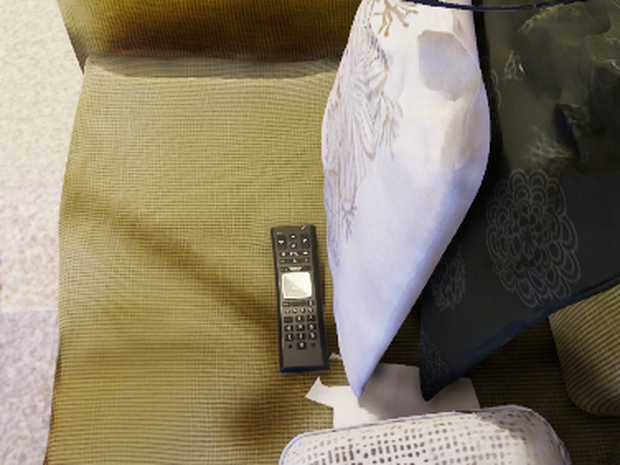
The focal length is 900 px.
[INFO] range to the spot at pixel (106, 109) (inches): 48
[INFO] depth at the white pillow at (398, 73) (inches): 31
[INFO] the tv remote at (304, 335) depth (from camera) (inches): 40
